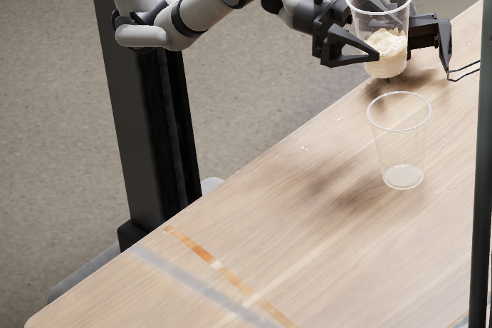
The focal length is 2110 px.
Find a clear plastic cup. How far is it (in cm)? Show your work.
Pixel: (391, 123)
Edge pixels: (390, 187), (401, 91)
Size in the image = √((401 − 390)² + (187 − 91)²) = 97 px
Real size ≈ 14.3 cm
Depth = focal length × real size ÷ size in the image = 2110 × 14.3 ÷ 97 = 311.1 cm
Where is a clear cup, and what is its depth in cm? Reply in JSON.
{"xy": [391, 20], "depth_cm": 296.4}
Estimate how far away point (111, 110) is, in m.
4.768
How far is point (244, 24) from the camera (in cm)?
498.7
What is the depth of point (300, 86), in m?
4.777
